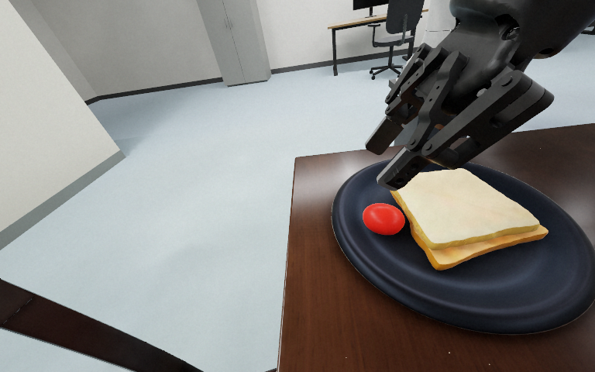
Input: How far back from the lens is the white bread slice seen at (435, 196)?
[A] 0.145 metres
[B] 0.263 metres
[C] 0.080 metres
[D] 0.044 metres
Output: B
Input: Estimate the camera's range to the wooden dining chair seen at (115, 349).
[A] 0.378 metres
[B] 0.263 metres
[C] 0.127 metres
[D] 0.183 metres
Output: B
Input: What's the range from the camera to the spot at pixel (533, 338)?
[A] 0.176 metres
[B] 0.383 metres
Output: A
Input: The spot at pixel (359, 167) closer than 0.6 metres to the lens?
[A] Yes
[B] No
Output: A
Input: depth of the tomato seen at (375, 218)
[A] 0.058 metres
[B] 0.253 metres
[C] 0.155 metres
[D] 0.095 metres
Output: B
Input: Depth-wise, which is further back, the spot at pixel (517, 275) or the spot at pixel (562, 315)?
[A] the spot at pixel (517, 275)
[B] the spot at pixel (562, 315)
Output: A
